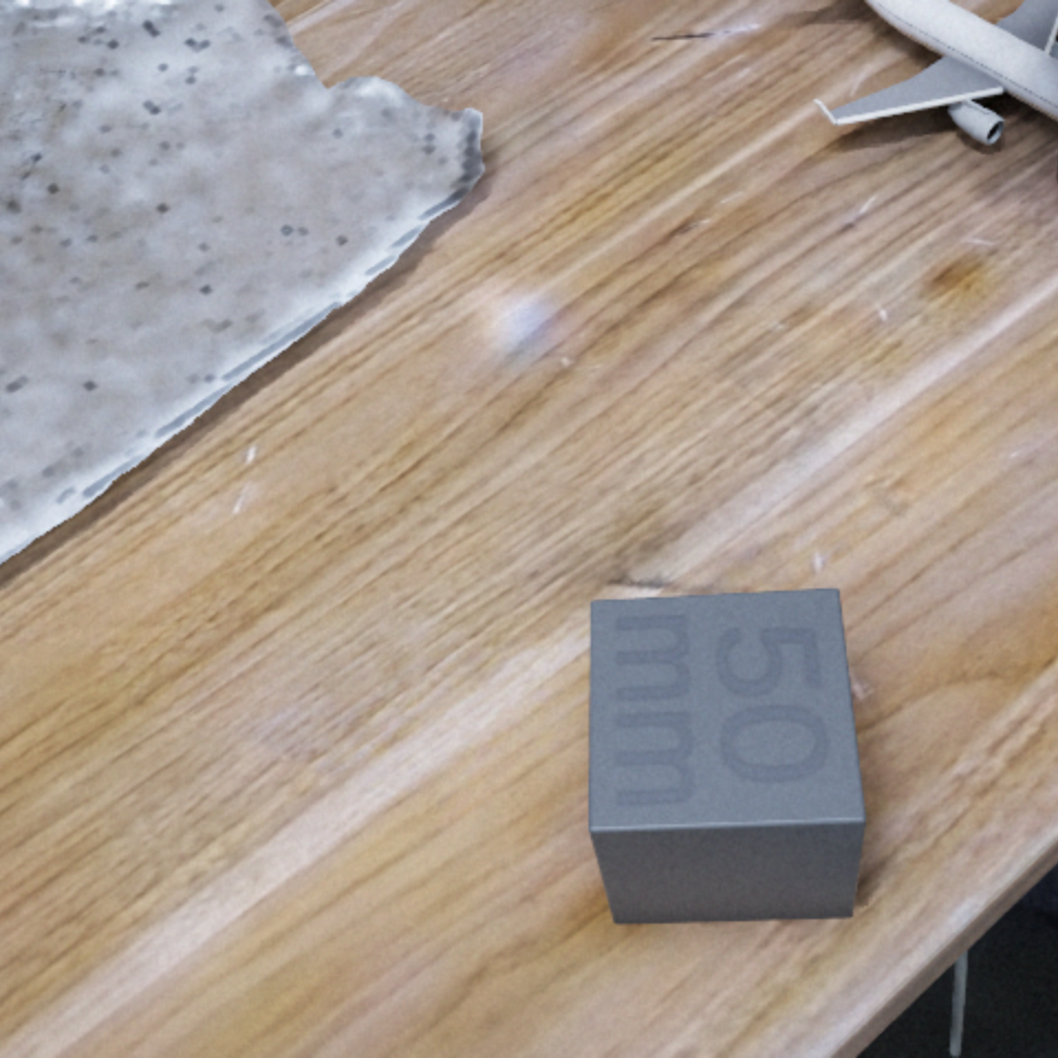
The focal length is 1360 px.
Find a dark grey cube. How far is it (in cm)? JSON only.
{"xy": [763, 686], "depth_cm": 27.1}
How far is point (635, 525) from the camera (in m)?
0.36
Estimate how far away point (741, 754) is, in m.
0.26
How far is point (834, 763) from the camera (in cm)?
26.0
